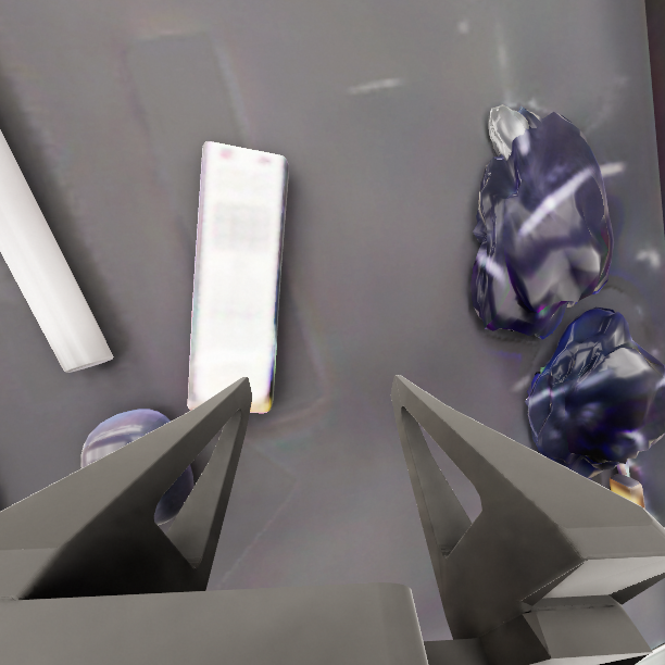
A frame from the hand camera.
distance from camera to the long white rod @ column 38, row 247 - 12.7 centimetres
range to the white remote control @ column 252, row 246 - 14.5 centimetres
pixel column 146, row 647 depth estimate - 2.6 centimetres
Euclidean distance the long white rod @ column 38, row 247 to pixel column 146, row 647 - 19.8 centimetres
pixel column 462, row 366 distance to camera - 19.4 centimetres
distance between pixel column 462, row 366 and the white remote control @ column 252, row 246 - 19.2 centimetres
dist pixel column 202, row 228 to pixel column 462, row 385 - 23.1 centimetres
